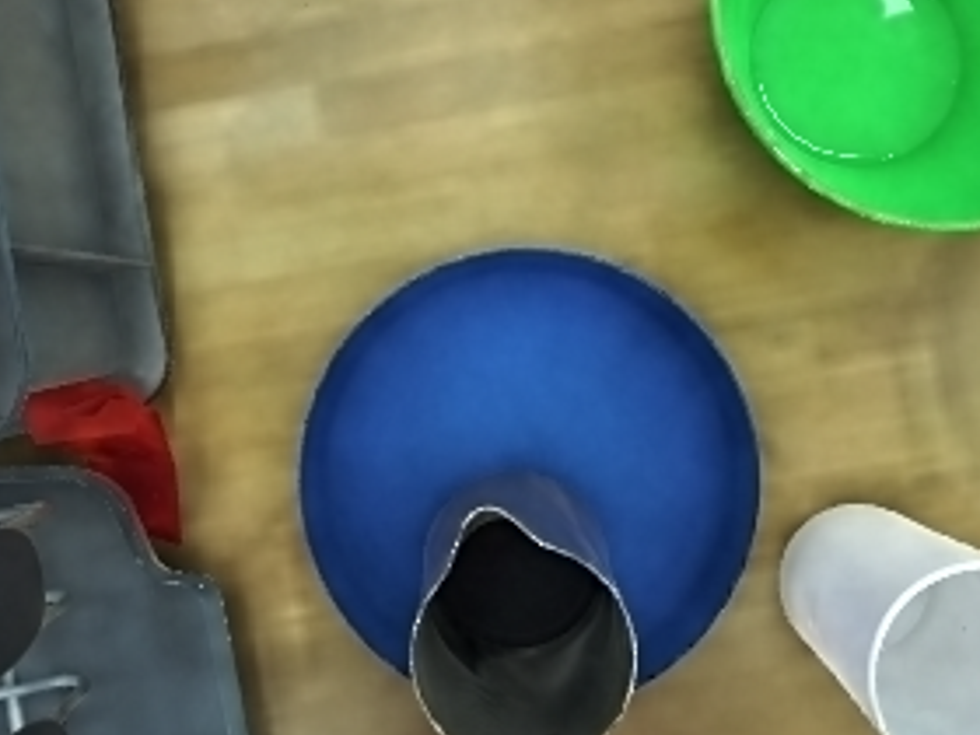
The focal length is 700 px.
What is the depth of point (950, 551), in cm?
22.6
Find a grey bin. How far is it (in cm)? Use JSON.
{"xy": [50, 152], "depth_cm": 26.3}
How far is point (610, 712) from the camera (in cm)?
21.5
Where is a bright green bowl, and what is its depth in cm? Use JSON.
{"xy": [964, 71], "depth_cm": 29.2}
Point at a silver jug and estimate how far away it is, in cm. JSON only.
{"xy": [544, 596], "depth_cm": 29.2}
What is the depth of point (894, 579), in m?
0.22
